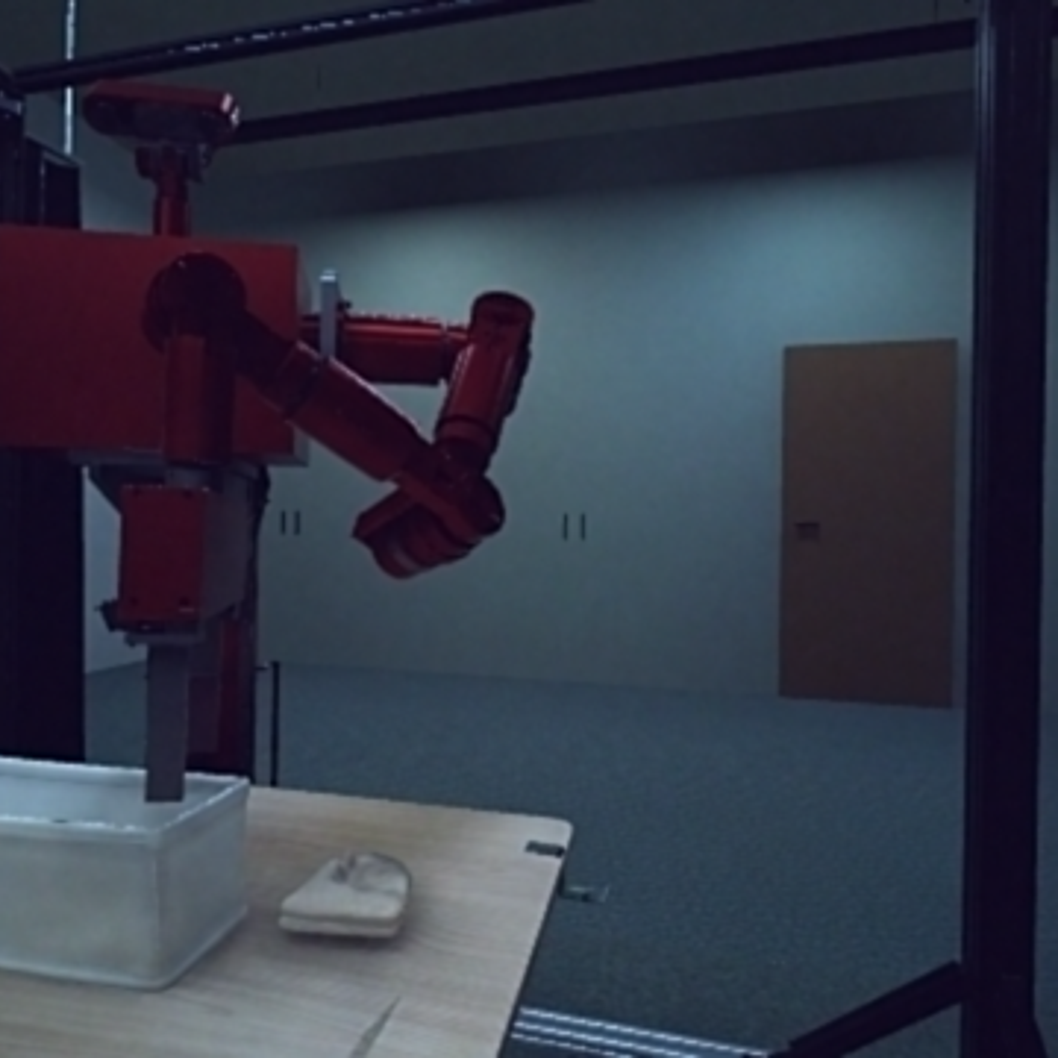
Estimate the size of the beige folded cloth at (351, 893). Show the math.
True size: about 7.9 cm
Opposite edges: (300, 890), (407, 897)
Size in the image = sqrt((407 - 300)^2 + (897 - 890)^2) = 107 px
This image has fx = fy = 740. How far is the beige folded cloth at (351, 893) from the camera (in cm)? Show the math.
Distance = focal length * true size / size in the image = 740 * 7.9 / 107 = 54.6 cm
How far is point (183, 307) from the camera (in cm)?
47.4
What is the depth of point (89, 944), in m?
0.47
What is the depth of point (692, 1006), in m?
1.48
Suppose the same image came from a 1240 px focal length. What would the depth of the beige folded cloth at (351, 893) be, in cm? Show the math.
Distance = focal length * true size / size in the image = 1240 * 7.9 / 107 = 91.6 cm
